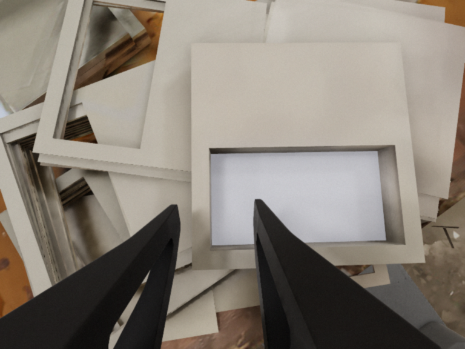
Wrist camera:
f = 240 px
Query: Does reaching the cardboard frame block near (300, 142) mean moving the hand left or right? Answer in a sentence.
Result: Relative to the end effector, the cardboard frame block near (300, 142) falls on the right.
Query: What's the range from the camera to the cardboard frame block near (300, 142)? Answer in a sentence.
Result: From the lens, the cardboard frame block near (300, 142) is about 13.0 centimetres away.
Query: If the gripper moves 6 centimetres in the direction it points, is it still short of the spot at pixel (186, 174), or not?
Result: nope
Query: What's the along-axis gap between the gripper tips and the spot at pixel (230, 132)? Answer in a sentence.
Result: Along the gripper's pointing direction, the spot at pixel (230, 132) lies ahead of the fingertips by 3.7 centimetres.
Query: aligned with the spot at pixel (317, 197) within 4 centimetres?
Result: nope
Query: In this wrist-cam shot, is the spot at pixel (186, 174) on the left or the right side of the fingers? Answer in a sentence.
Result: Aligning the TCP with the spot at pixel (186, 174) requires a shift to the left.
